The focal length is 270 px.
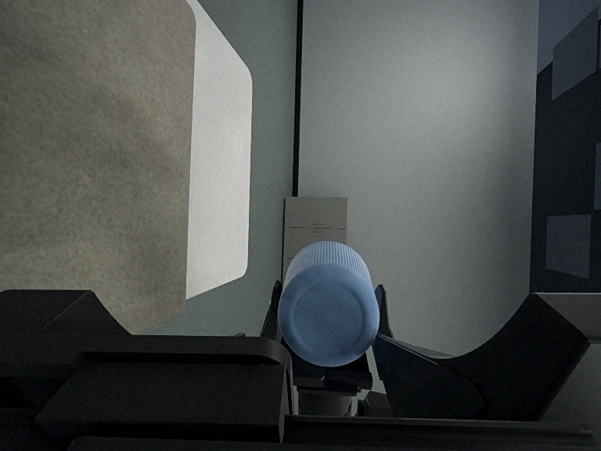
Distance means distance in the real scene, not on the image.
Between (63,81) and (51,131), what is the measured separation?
5.3cm

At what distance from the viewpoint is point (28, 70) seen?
23.2 cm

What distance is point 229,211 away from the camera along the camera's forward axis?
26.42 inches

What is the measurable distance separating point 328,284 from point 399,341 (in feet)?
0.14

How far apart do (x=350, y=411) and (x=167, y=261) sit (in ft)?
1.03

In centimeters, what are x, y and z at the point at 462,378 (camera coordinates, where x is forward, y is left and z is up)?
(6.7, -4.1, -3.9)

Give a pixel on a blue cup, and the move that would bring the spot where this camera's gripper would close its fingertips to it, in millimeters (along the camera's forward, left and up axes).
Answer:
(327, 294), offset (-6, -9, 28)

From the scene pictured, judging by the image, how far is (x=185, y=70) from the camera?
427mm

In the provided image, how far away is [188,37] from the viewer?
432 mm

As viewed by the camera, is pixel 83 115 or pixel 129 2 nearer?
pixel 83 115

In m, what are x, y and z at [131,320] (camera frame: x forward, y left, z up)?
(0.343, 0.217, -0.122)

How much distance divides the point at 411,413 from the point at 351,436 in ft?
0.28

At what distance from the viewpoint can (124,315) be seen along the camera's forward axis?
1.091 ft

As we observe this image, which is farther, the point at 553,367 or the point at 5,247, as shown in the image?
the point at 5,247

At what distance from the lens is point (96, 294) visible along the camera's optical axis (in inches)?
11.68

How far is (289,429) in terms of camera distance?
0.116ft

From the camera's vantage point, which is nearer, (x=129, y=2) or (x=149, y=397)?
(x=149, y=397)

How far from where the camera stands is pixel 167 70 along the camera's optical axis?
38.9 centimetres
